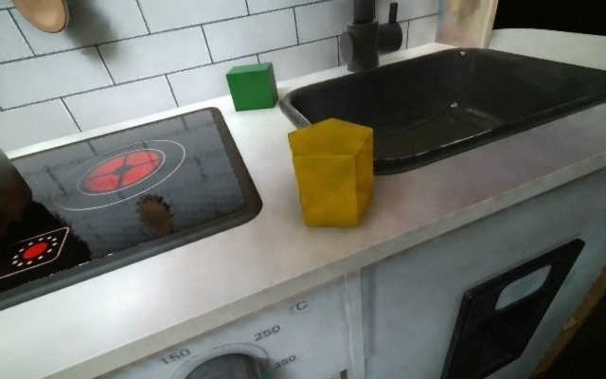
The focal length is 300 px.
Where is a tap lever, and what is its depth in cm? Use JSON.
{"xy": [396, 27], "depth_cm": 33.4}
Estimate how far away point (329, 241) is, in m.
0.143
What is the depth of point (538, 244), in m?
0.220
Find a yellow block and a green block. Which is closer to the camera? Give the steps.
Yellow block: at (346, 167), depth ≈ 12.7 cm
Green block: at (254, 90), depth ≈ 28.5 cm
Depths: 12.7 < 28.5
Answer: yellow block
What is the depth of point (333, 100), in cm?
32.5
